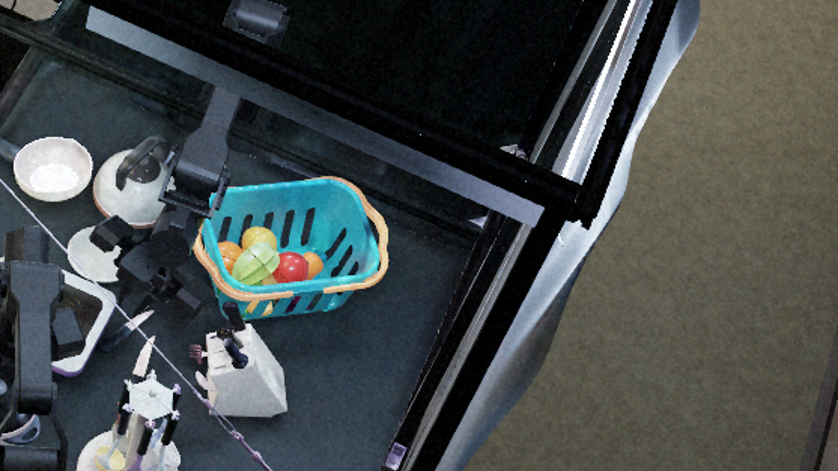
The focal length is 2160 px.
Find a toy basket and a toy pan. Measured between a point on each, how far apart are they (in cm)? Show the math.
Toy basket: at (349, 205), depth ≈ 313.3 cm
Toy pan: at (56, 157), depth ≈ 320.4 cm
Gap in the image plane ≈ 43.8 cm
Depth gap = 320.4 - 313.3 = 7.1 cm
Total distance = √(gap in the image plane² + depth gap²) = √(43.8² + 7.1²) = 44.4 cm
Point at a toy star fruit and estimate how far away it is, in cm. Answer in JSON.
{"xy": [250, 264], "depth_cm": 308.2}
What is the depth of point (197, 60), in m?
1.698
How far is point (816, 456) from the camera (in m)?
4.043
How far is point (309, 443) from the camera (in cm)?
301.6
